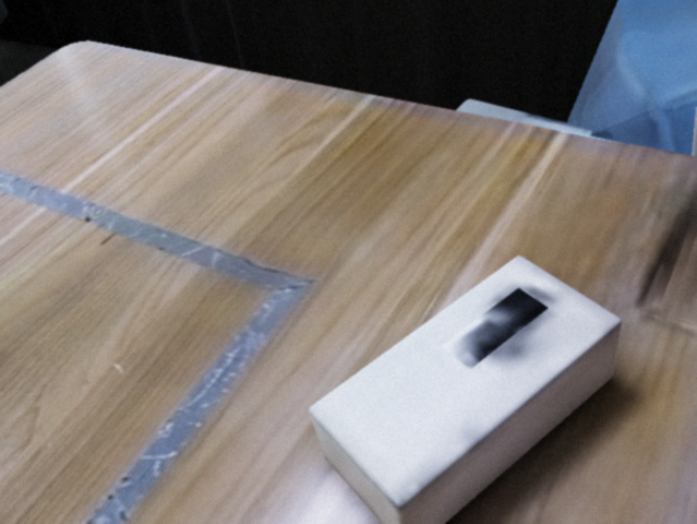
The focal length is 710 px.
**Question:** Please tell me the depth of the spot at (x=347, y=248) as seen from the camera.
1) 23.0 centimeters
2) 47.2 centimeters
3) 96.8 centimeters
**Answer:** 2

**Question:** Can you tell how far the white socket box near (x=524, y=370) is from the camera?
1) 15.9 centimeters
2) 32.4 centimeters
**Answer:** 2

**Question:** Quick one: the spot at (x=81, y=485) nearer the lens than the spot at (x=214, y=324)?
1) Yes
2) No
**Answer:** 1

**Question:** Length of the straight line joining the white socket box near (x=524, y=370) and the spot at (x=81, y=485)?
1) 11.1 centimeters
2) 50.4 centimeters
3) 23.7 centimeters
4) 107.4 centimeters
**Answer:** 3

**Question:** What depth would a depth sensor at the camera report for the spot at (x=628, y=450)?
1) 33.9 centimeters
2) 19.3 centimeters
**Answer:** 1

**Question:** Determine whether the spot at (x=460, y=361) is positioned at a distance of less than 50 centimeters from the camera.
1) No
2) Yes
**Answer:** 2

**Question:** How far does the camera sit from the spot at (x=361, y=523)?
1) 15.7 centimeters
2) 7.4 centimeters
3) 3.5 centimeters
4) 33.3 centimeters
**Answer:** 4

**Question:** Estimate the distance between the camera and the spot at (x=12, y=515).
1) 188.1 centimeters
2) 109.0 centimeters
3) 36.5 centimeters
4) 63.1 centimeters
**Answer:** 3

